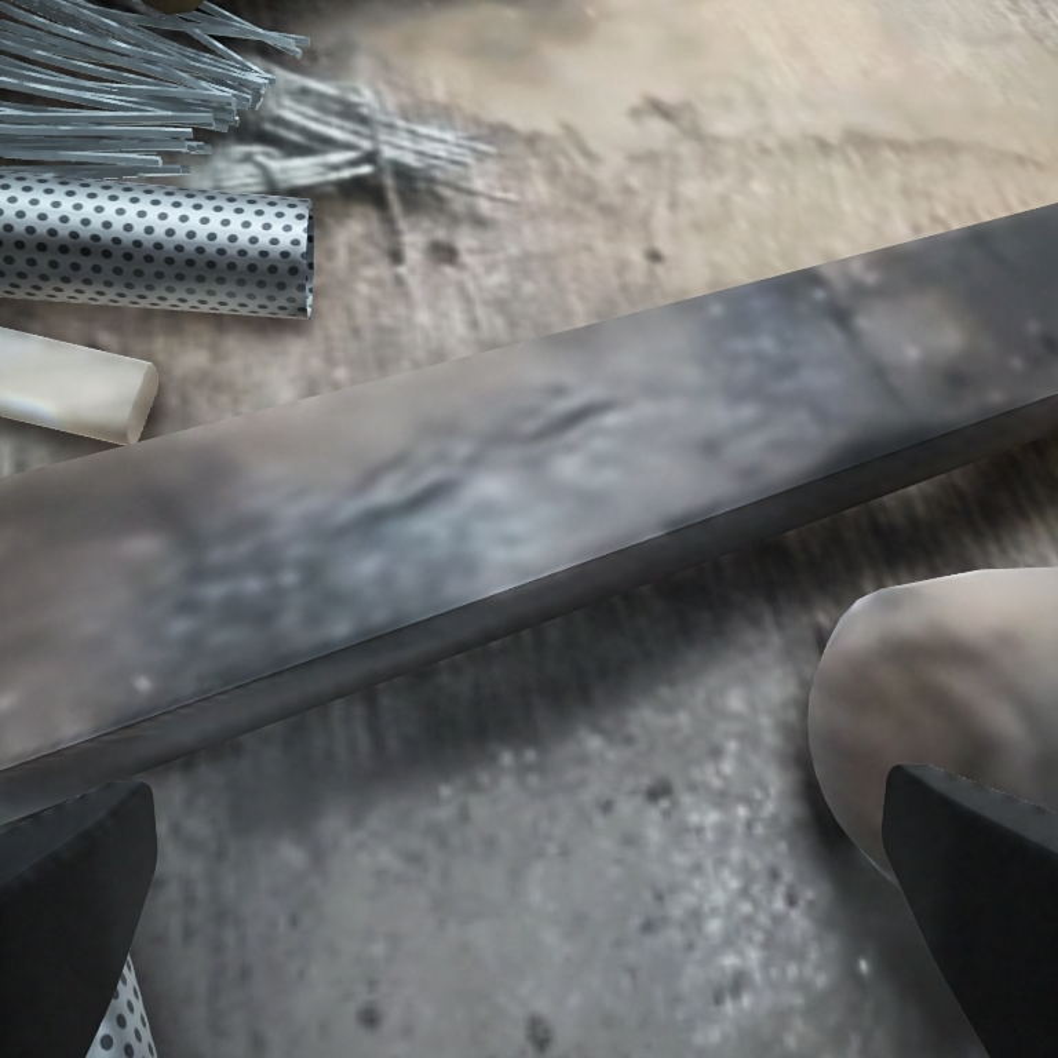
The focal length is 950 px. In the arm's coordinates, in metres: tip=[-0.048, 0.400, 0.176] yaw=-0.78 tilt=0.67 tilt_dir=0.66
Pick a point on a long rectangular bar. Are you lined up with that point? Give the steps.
Long rectangular bar: pixel (314, 528)
Where the gripper would land if it went straight down: (439, 898)
Offset right in the image ≈ -0.031 m
Offset up in the image ≈ 0.074 m
Image right, in the arm's axes = (cos(yaw), sin(yaw)) = (cos(-0.78), sin(-0.78)) = (0.711, -0.703)
Image up, in the arm's axes = (-sin(yaw), cos(yaw)) = (0.703, 0.711)
Move = offset right × image right + offset up × image up = -0.031 × (0.711, -0.703) + 0.074 × (0.703, 0.711) = (0.030, 0.074) m
Target = tip + move = (-0.048, 0.400) + (0.030, 0.074) = (-0.018, 0.474) m
Distance to move = √(0.030² + 0.074²) = 0.080 m
Lined up (within 0.02 m)? 0.080 ≥ 0.02, so no
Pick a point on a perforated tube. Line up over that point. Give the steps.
Perforated tube: pixel (79, 251)
Where the gripper would land if it went straight down: (439, 898)
Offset right in the image ≈ -0.097 m
Offset up in the image ≈ 0.155 m
Image right, in the arm's axes = (cos(yaw), sin(yaw)) = (cos(-0.78), sin(-0.78)) = (0.711, -0.703)
Image up, in the arm's axes = (-sin(yaw), cos(yaw)) = (0.703, 0.711)
Move = offset right × image right + offset up × image up = -0.097 × (0.711, -0.703) + 0.155 × (0.703, 0.711) = (0.040, 0.178) m
Target = tip + move = (-0.048, 0.400) + (0.040, 0.178) = (-0.008, 0.578) m
Distance to move = √(0.040² + 0.178²) = 0.182 m
Lined up to begin with (within 0.02 m)? 0.182 ≥ 0.02, so no
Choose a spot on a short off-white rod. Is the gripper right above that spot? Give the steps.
Short off-white rod: pixel (127, 396)
Where the gripper would land if it went straight down: (439, 898)
Offset right in the image ≈ -0.083 m
Offset up in the image ≈ 0.122 m
Image right, in the arm's axes = (cos(yaw), sin(yaw)) = (cos(-0.78), sin(-0.78)) = (0.711, -0.703)
Image up, in the arm's axes = (-sin(yaw), cos(yaw)) = (0.703, 0.711)
Move = offset right × image right + offset up × image up = -0.083 × (0.711, -0.703) + 0.122 × (0.703, 0.711) = (0.027, 0.145) m
Target = tip + move = (-0.048, 0.400) + (0.027, 0.145) = (-0.021, 0.545) m
Distance to move = √(0.027² + 0.145²) = 0.147 m
Lined up (within 0.02 m)? 0.147 ≥ 0.02, so no
